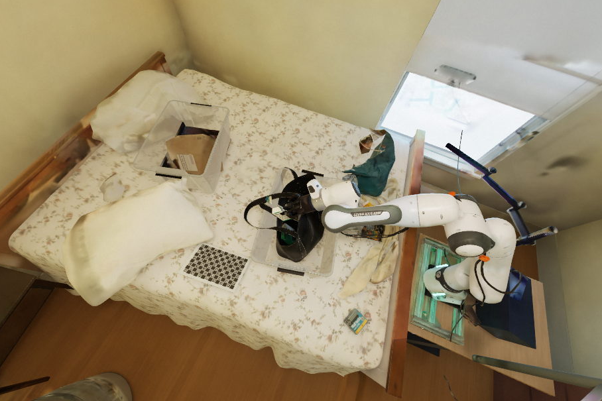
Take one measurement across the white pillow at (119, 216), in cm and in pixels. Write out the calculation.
True size ≈ 47.9 cm
Edge pixels: (101, 185), (147, 263)
Apparent size = sqrt((147 - 101)^2 + (263 - 185)^2) = 91 px
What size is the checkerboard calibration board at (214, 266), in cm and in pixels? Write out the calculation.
True size ≈ 30.6 cm
Edge pixels: (189, 257), (242, 276)
Apparent size = sqrt((242 - 189)^2 + (276 - 257)^2) = 56 px
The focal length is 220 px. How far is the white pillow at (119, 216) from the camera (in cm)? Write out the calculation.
Depth = focal length * true size / apparent size = 220 * 47.9 / 91 = 115.8 cm
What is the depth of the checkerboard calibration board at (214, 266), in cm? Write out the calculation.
Depth = focal length * true size / apparent size = 220 * 30.6 / 56 = 120.2 cm
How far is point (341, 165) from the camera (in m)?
1.597
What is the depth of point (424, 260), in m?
1.238
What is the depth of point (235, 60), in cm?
198.8
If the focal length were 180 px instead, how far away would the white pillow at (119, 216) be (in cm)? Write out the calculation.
Depth = focal length * true size / apparent size = 180 * 47.9 / 91 = 94.7 cm
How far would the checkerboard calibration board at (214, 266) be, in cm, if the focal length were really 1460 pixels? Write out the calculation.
Depth = focal length * true size / apparent size = 1460 * 30.6 / 56 = 797.8 cm
